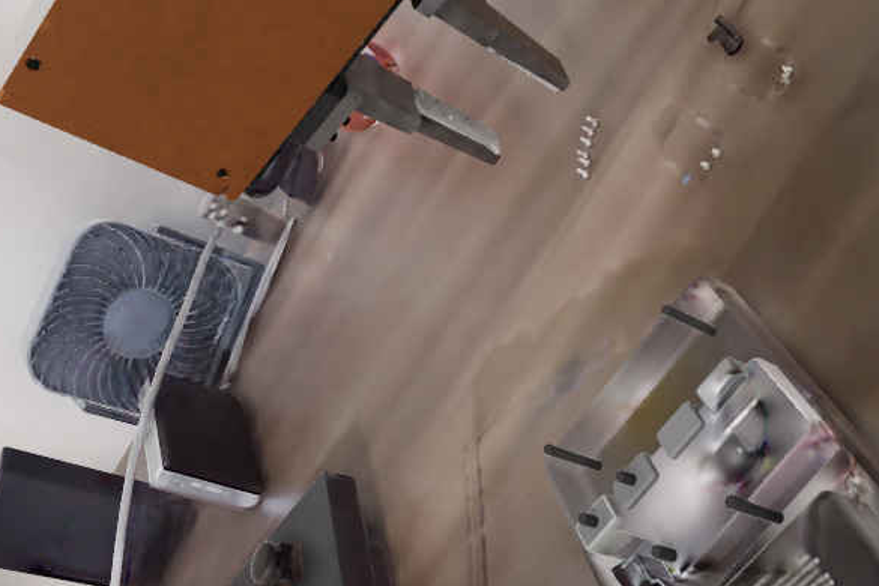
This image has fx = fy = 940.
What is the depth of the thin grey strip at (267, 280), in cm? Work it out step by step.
True size ≈ 11.6 cm
Opposite edges: (222, 389), (294, 216)
Size in pixels = √((294 - 222)² + (389 - 216)²) = 187 px
Depth = focal length · true size / size in pixels = 940 · 11.6 / 187 = 58.3 cm
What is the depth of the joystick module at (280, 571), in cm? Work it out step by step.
True size ≈ 2.0 cm
Opposite edges: (251, 571), (302, 571)
Size in pixels = 302 - 251 = 51 px
Depth = focal length · true size / size in pixels = 940 · 2.0 / 51 = 36.9 cm
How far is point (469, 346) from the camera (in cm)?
40.1
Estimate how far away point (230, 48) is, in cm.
29.3
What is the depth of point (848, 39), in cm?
30.1
